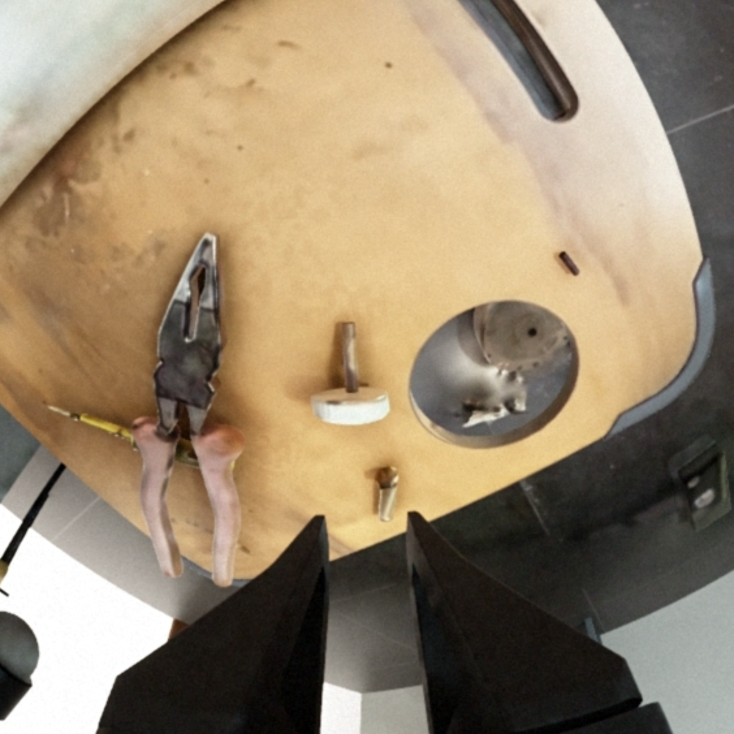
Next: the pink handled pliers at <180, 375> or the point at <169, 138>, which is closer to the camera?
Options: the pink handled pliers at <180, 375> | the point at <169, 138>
the point at <169, 138>
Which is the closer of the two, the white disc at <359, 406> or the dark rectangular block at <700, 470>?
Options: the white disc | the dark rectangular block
the white disc
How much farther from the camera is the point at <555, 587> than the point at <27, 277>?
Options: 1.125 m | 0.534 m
1.125 m
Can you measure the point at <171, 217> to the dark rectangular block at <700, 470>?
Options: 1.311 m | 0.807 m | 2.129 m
1.311 m
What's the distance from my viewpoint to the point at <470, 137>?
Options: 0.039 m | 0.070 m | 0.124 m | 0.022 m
0.124 m
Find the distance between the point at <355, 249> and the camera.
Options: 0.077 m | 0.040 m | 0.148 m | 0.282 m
0.148 m
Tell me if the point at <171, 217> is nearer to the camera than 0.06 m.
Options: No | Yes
No
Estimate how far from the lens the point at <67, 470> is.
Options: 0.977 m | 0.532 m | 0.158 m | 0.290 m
0.977 m
